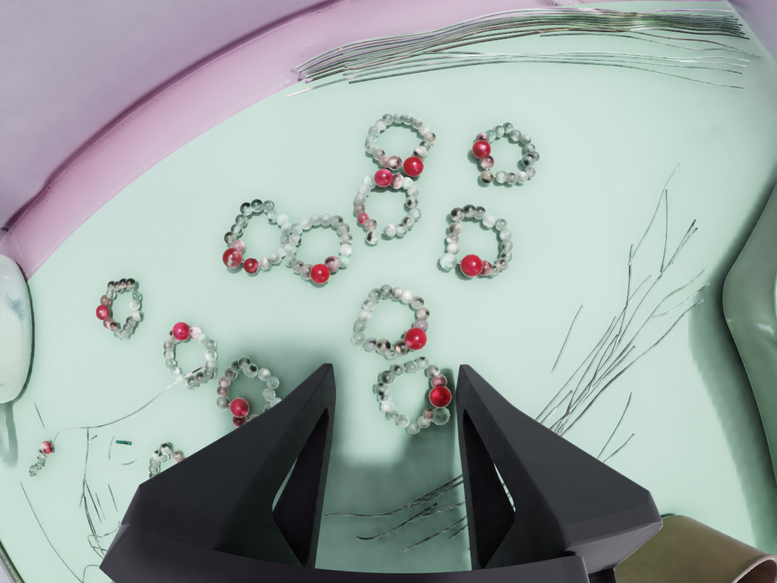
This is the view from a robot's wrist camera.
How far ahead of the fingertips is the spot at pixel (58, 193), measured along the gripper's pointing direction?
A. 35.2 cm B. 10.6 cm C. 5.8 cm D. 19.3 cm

C

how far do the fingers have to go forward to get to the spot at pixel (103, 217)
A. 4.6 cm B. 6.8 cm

A

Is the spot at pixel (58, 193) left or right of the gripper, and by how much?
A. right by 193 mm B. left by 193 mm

B

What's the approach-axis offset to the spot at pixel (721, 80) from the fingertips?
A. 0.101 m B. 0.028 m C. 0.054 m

A

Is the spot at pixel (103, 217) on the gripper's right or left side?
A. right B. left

B

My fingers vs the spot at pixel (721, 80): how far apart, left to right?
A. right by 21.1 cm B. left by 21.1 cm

A

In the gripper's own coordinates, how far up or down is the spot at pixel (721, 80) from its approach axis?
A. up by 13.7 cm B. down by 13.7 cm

A

